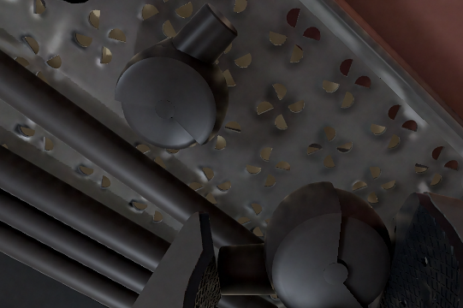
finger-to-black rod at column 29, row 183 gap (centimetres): 10.5
